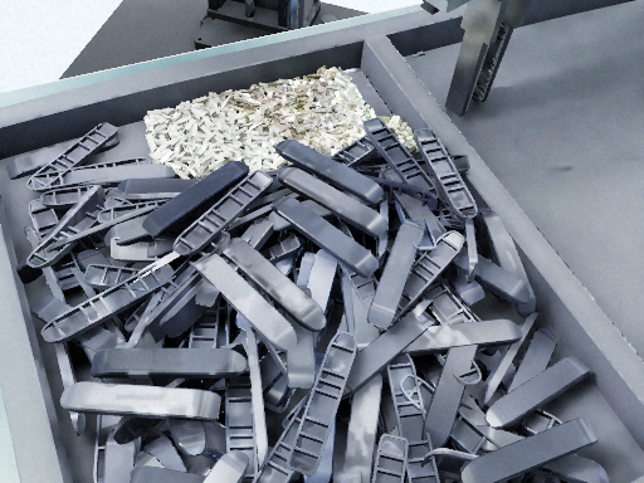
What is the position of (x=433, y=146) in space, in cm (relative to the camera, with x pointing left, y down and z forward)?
(-5.7, -4.9, 34.5)

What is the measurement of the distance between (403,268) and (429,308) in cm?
2.4

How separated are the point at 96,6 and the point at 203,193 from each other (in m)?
1.569

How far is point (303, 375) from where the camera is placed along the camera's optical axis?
0.262m

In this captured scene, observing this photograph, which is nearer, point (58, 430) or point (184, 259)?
point (58, 430)

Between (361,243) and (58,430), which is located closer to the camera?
(58,430)

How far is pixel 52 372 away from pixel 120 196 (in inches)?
3.59

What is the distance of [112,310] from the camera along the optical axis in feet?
0.941

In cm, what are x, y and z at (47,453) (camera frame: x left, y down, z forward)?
(10.2, 7.9, 25.0)

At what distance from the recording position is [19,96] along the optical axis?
0.405 metres

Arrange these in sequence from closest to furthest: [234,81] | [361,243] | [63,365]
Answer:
[63,365] < [361,243] < [234,81]

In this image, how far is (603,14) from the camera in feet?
1.561

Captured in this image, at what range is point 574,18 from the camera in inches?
18.54

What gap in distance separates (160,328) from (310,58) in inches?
7.75

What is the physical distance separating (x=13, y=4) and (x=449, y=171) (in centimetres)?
166.7

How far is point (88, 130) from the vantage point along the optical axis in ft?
1.227

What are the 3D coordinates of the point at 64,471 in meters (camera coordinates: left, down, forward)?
(0.098, 0.087, 0.256)

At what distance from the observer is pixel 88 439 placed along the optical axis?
0.906 ft

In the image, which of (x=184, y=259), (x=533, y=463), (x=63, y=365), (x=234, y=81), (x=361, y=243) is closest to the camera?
(x=533, y=463)

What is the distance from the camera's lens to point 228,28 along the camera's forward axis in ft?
3.739

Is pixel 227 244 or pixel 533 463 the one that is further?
pixel 227 244

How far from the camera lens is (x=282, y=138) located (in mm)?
375

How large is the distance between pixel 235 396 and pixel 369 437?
0.187 ft
